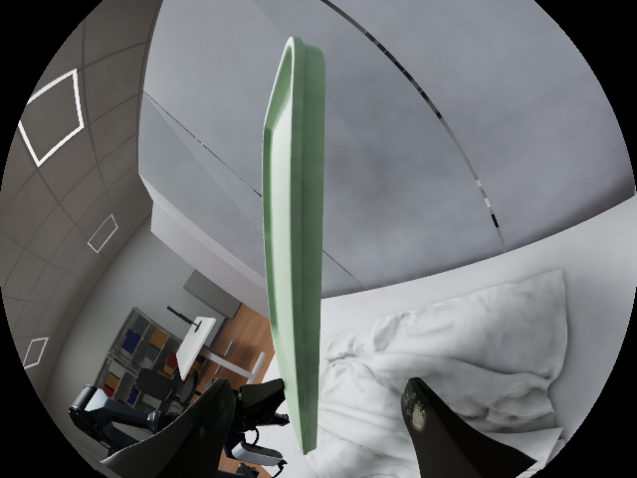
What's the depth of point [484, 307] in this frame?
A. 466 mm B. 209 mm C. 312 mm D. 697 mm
C
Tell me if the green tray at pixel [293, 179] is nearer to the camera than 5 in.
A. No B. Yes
B
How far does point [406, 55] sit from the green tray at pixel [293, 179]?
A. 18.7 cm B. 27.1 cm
B
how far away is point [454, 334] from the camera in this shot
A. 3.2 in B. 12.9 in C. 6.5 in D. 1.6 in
B
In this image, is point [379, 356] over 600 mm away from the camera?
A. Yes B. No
B
